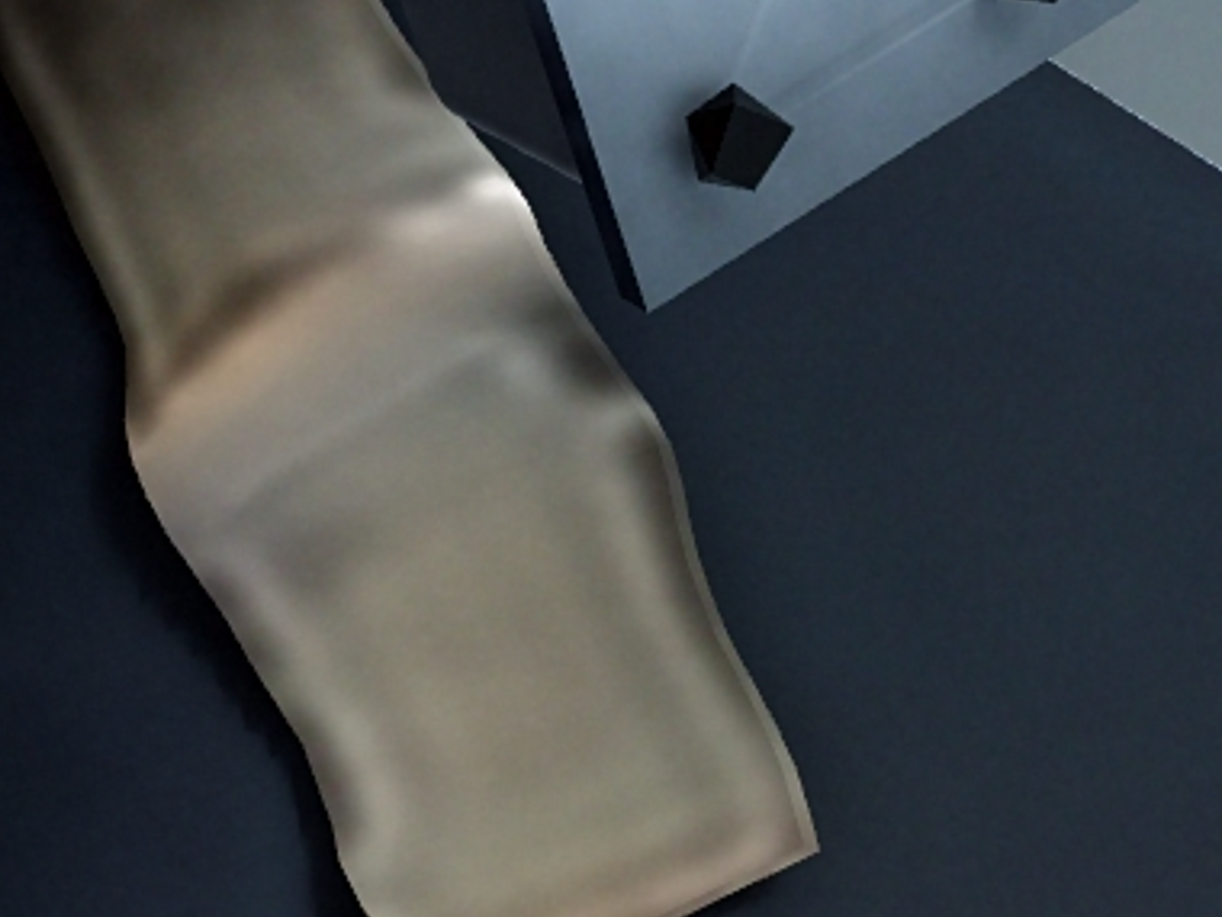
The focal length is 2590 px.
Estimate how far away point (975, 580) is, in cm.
18.2
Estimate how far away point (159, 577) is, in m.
0.18
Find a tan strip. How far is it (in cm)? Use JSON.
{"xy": [464, 770], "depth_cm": 17.1}
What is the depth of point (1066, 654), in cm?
17.9
